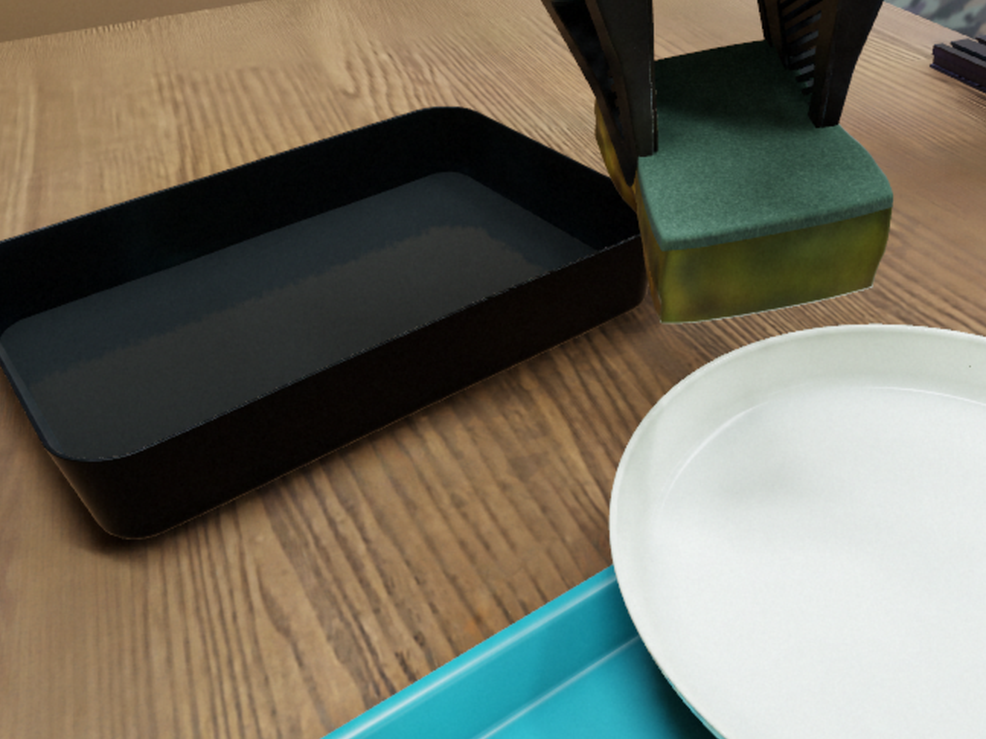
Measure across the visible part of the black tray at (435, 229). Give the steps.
Actual size ~ 27.1 cm
Edge pixels: (25, 412), (566, 156)
Size in the image = sqrt((566 - 25)**2 + (412 - 156)**2) = 599 px
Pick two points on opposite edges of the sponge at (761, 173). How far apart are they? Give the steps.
Actual size ~ 6.5 cm
Edge pixels: (637, 217), (857, 140)
Size in the image = sqrt((857 - 637)**2 + (217 - 140)**2) = 233 px
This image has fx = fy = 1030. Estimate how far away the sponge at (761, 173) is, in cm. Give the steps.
Distance from the camera = focal length * actual size / size in the image = 1030 * 6.5 / 233 = 28.7 cm
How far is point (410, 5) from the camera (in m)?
0.871
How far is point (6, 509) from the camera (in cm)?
38.2
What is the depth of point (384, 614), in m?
0.330
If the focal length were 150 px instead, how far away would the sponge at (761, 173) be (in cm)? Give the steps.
Distance from the camera = focal length * actual size / size in the image = 150 * 6.5 / 233 = 4.2 cm
